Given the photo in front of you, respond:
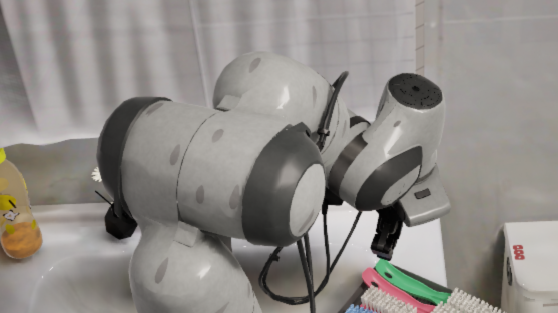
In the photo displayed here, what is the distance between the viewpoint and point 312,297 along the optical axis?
3.517ft

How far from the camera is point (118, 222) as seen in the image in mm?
1904

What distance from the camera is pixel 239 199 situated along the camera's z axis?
3.163ft

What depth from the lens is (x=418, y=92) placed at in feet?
4.47

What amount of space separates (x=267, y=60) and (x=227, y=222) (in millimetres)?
172

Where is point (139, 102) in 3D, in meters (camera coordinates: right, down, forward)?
(-0.128, -0.050, 1.035)

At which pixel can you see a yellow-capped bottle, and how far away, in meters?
(5, 194), 1.819 meters

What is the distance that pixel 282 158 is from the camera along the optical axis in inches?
37.87

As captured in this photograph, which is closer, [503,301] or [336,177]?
[336,177]

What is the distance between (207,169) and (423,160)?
0.51 metres

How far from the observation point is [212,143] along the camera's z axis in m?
0.98

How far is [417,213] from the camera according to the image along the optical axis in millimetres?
1438

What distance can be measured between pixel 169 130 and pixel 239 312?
185 millimetres

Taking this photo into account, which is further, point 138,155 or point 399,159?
point 399,159

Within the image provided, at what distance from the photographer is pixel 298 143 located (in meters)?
0.98

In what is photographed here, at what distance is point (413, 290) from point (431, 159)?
1.314ft

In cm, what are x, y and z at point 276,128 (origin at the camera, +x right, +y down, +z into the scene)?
(-0.2, -2.5, 100.2)
